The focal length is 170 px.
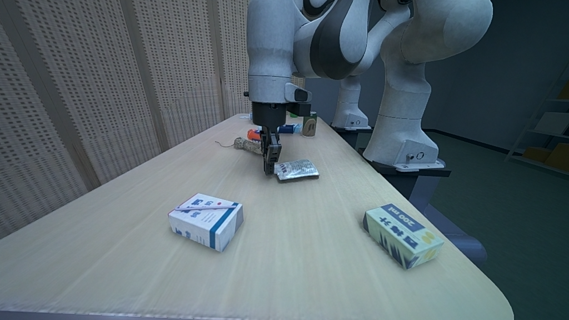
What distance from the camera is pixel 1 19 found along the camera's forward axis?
0.676 metres

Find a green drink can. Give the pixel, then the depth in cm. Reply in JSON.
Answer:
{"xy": [310, 124], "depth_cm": 78.3}

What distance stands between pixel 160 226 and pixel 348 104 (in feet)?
3.096

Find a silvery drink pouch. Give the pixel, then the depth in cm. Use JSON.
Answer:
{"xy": [295, 167], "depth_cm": 42.8}

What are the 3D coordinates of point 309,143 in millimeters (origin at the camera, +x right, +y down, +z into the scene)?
(107, -71, 723)

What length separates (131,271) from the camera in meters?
0.212

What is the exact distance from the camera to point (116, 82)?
1.061 meters

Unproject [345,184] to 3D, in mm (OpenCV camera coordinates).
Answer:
(157, 62, 424)

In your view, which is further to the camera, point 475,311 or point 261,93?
point 261,93

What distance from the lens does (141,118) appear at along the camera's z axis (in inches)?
48.54

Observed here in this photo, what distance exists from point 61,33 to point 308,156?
1368 millimetres

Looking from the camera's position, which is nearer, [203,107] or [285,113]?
[285,113]

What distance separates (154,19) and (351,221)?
166.7 cm

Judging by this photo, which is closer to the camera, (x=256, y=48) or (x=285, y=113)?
(x=256, y=48)

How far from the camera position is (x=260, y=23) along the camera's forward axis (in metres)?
0.270

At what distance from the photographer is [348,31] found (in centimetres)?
24.5

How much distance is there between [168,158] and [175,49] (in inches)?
44.68

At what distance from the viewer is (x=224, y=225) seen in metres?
0.236

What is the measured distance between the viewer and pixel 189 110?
1.388m
